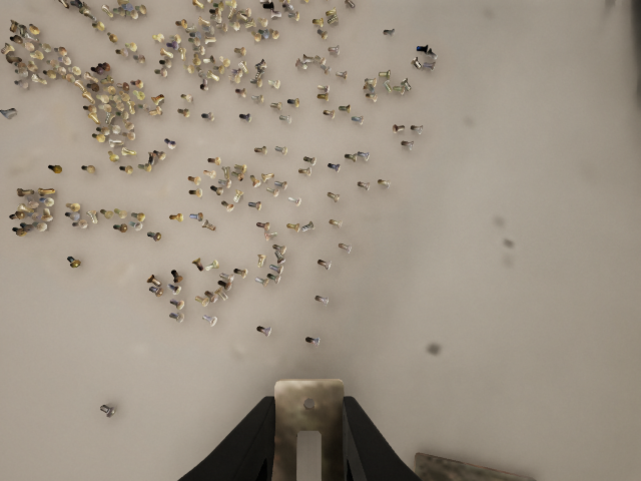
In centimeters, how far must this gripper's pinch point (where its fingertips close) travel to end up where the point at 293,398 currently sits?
0.6

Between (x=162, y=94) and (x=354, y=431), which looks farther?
(x=162, y=94)

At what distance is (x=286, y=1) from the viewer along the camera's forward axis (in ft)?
0.53

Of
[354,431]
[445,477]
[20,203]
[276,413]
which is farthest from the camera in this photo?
[20,203]

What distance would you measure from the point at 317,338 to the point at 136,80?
14.9 centimetres

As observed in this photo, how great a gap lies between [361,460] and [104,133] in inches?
6.62

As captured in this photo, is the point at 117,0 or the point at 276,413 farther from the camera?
the point at 117,0

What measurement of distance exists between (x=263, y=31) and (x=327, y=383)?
6.50 inches

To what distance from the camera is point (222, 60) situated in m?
0.15

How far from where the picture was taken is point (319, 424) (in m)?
0.09

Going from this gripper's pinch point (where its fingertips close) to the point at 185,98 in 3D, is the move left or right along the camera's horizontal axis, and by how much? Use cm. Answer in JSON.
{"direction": "left", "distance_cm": 6.2}

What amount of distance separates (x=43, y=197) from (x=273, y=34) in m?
0.13

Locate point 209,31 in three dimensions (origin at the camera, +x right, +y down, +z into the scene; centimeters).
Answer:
(-5.7, -10.7, 15.7)

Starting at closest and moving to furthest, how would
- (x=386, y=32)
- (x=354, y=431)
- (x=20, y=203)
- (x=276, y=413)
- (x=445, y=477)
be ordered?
1. (x=354, y=431)
2. (x=276, y=413)
3. (x=445, y=477)
4. (x=20, y=203)
5. (x=386, y=32)

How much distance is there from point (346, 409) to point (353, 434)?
0.01m

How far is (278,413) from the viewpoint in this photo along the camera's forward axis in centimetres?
9.0

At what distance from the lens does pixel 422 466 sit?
0.379 ft

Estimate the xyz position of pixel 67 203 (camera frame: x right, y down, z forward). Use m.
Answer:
(-0.114, -0.016, 0.138)

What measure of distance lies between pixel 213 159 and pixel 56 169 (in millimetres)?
73

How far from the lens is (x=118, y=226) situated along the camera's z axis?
5.33 inches

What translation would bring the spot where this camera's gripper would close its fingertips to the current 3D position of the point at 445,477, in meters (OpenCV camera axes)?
(0.050, 0.037, 0.024)

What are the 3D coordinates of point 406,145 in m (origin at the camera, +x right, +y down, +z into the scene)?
(0.040, -0.044, 0.144)

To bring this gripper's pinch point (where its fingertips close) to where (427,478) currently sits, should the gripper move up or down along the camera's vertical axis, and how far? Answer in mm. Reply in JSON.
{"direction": "down", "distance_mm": 38}

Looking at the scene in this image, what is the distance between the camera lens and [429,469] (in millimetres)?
115

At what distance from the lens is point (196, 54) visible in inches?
6.09

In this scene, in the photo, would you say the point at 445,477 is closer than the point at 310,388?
No

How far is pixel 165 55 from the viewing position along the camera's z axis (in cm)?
15.6
